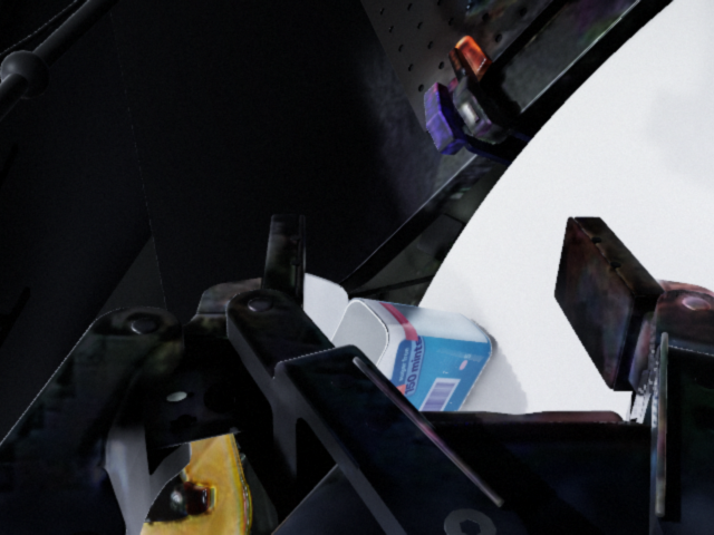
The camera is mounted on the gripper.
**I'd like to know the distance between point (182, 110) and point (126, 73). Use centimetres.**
23.1

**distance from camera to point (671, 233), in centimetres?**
35.7

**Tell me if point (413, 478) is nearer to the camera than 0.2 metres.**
Yes.

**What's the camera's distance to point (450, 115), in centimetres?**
53.1

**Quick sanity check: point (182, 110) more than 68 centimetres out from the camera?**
Yes.

